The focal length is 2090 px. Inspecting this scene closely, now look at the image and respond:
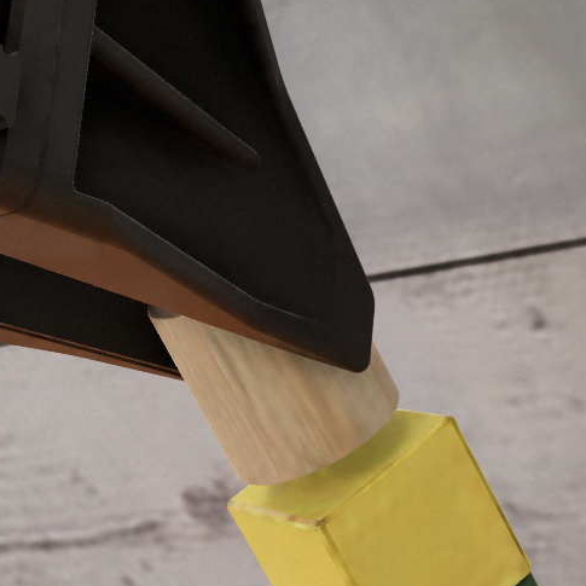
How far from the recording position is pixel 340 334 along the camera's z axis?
30.4 cm

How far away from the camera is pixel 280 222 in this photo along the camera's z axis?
296 mm

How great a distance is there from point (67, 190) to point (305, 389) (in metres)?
0.07

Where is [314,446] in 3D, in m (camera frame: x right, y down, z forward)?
(0.003, 0.023, 0.309)

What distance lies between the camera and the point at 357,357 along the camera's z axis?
307 millimetres

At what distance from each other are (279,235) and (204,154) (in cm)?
1.8

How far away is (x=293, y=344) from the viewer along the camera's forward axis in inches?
11.65

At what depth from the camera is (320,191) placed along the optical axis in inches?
11.90

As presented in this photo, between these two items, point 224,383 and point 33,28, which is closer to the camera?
point 33,28

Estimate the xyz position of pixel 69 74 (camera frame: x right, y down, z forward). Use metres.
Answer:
(-0.026, -0.026, 0.247)

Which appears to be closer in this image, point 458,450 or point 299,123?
point 299,123

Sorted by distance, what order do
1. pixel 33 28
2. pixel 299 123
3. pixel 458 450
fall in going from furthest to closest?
1. pixel 458 450
2. pixel 299 123
3. pixel 33 28

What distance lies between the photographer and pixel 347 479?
31.6 cm

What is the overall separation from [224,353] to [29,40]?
7.5 cm

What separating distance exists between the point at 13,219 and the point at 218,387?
69mm

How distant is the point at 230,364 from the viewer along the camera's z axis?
1.001ft

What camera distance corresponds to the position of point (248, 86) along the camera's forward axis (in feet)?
0.97
